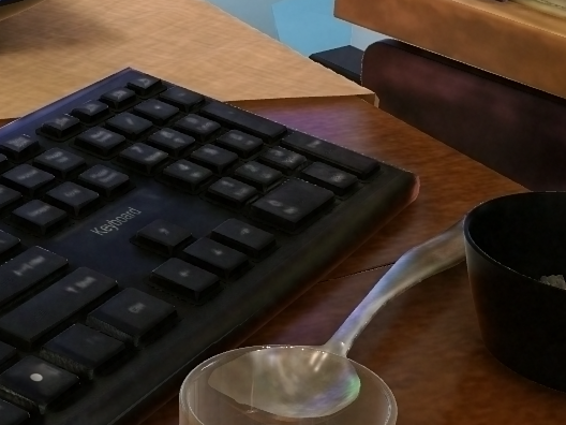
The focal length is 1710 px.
The camera sees the metal spoon at pixel (415, 266) at a depth of 584 mm.
The estimated depth of pixel (546, 62) from the camera is 769 mm.
Seen from the camera, pixel (225, 56) lies at a depth of 792 mm.
The distance from the camera to pixel (337, 60) is 936 mm.
Pixel (404, 334) has a depth from the camera of 567 mm.
From where the picture was taken, pixel (150, 368) is about 512 mm away.
The z-distance from the camera to pixel (62, 47) is 787 mm.
The distance from the metal spoon at pixel (415, 266) to pixel (337, 60) is 366 mm.
